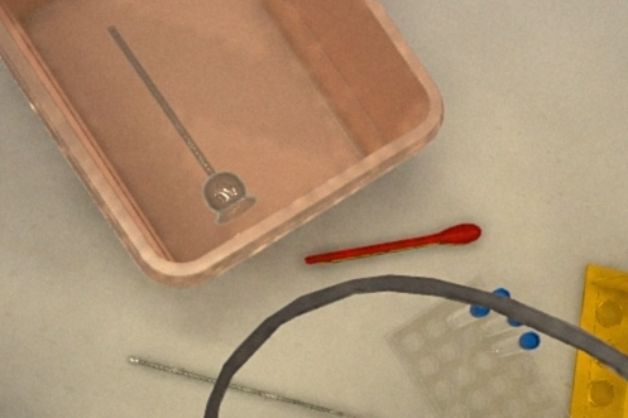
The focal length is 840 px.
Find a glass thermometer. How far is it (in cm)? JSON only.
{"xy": [273, 397], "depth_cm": 60.2}
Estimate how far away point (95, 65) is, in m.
0.631
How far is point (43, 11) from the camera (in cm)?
63.2
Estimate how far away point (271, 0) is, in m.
0.655
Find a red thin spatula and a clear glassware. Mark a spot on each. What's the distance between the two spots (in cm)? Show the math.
Red thin spatula: pixel (461, 234), depth ~ 65.8 cm
Clear glassware: pixel (224, 186), depth ~ 60.0 cm
Offset across the image ~ 17.6 cm
Depth offset = 65.8 - 60.0 = 5.8 cm
Total distance = sqrt(offset across the image**2 + depth offset**2) = sqrt(17.6**2 + 5.8**2) = 18.5 cm
